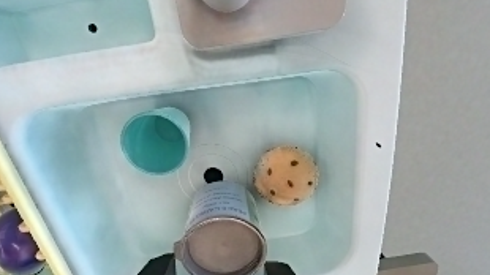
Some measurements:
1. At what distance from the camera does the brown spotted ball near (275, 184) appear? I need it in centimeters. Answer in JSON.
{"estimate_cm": 19.6}
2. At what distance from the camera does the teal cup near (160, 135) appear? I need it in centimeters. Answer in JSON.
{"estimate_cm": 20.4}
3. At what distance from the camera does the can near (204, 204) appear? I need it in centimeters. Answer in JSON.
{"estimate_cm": 19.0}
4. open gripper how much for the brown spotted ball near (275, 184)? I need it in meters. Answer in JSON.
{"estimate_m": 0.050}
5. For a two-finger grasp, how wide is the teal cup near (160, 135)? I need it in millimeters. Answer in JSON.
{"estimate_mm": 43}
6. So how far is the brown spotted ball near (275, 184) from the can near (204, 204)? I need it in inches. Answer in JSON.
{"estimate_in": 2.3}
